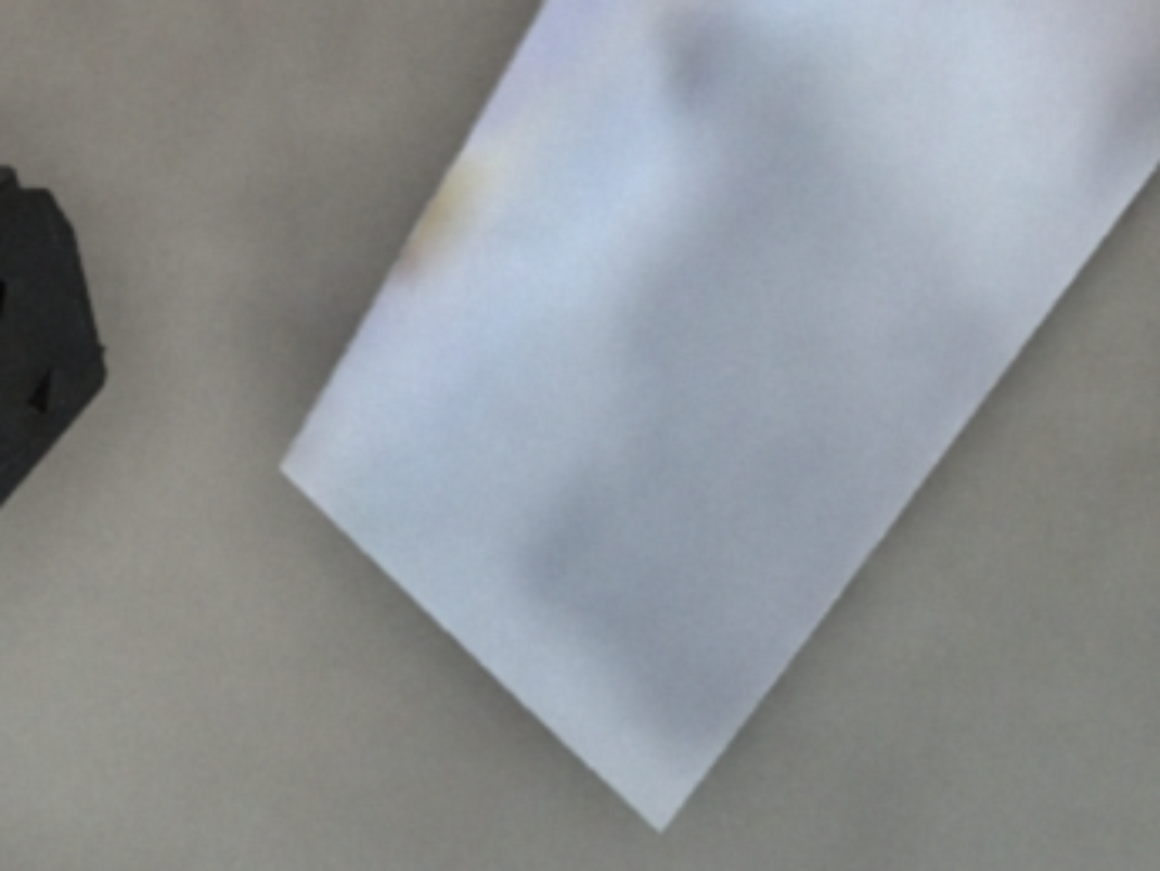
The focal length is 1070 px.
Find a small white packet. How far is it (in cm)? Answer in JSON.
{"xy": [939, 95], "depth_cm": 8.0}
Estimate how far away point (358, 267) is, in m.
0.09
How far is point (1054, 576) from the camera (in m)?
0.09
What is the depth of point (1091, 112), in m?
0.08
